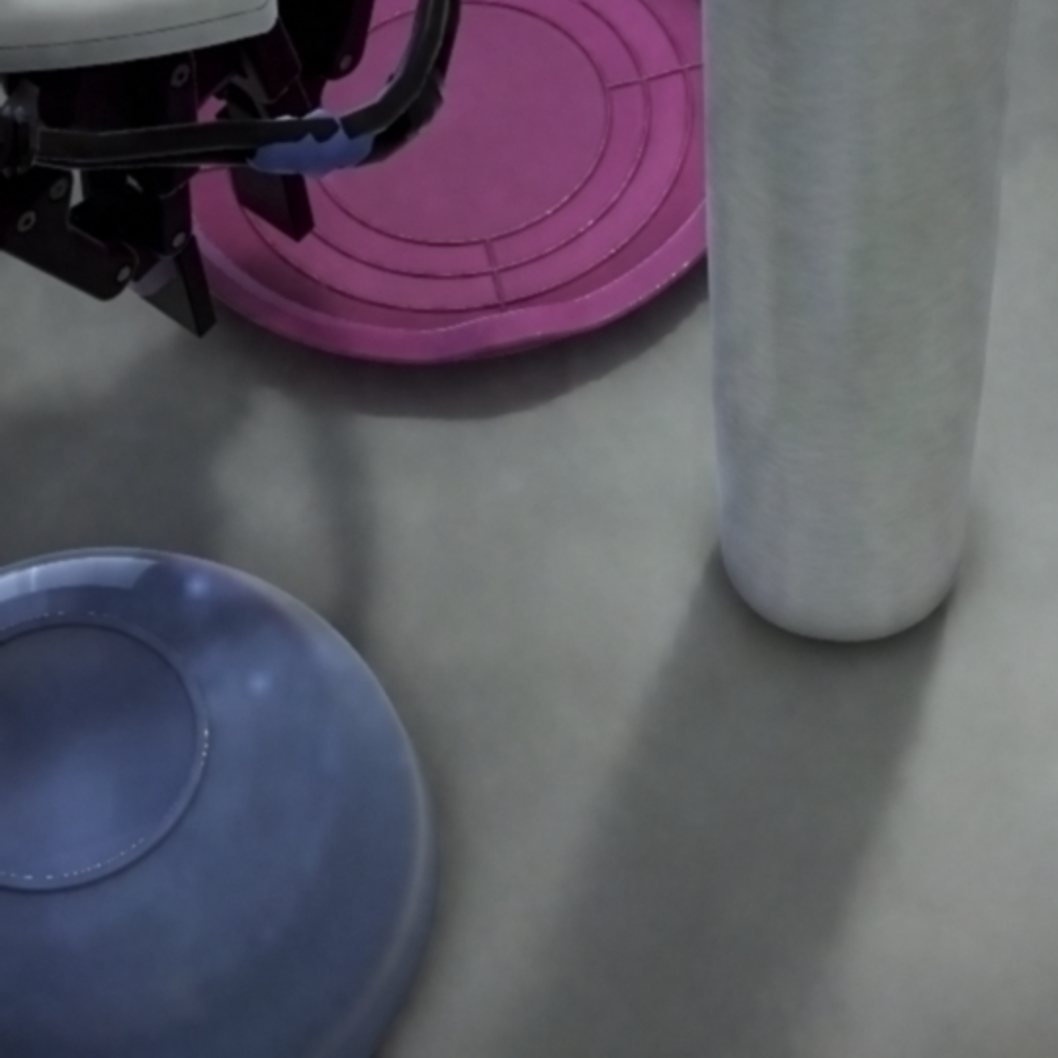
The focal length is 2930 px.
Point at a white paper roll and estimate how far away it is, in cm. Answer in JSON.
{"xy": [830, 145], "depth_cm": 54.8}
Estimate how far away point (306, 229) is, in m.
0.754
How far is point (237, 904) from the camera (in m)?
0.623
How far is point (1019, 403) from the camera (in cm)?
75.2
